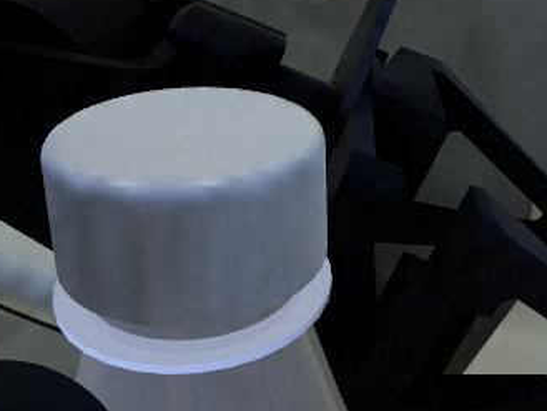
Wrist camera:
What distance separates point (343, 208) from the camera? 6.8 inches
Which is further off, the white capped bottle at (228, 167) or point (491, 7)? point (491, 7)
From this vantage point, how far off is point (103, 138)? 3.3 inches
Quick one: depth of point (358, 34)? 8.3 inches
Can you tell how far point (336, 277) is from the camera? 8.5 inches
